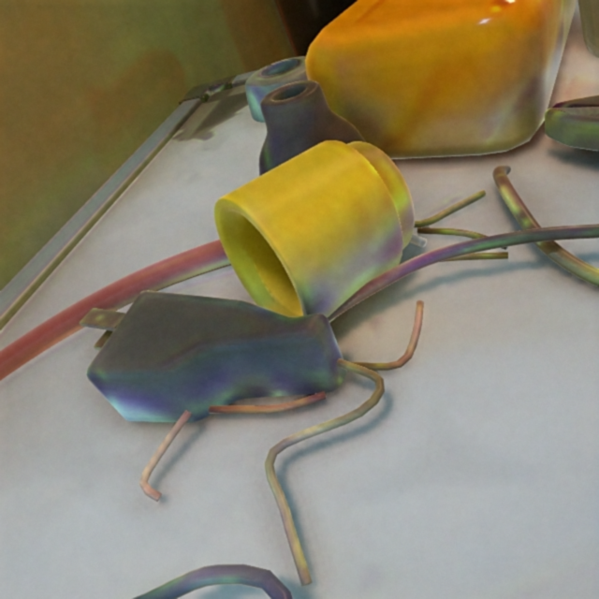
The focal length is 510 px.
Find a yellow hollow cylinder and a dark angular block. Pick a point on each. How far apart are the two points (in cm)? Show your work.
Yellow hollow cylinder: pixel (331, 203), depth: about 9.9 cm
Dark angular block: pixel (220, 358), depth: about 10.0 cm
Difference in the image plane: about 3.7 cm
Depth difference = 10.0 - 9.9 = 0.1 cm
Total distance = sqrt(difference in the image plane^2 + depth difference^2) = sqrt(3.7^2 + 0.1^2) = 3.7 cm
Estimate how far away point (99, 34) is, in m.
0.254
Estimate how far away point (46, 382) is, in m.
0.134
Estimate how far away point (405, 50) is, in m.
0.141
